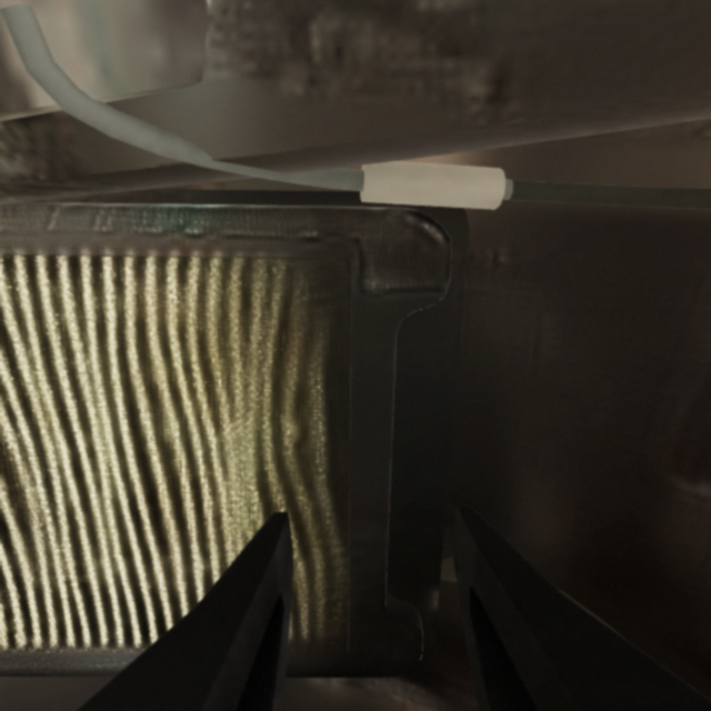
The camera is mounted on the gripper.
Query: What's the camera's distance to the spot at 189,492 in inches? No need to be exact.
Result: Somewhere near 5 inches.
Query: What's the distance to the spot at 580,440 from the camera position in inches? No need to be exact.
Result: It's about 5 inches away.
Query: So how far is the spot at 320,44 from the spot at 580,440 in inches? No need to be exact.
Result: The distance is about 4 inches.
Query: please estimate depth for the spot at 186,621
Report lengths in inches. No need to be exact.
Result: Estimated at 3 inches.
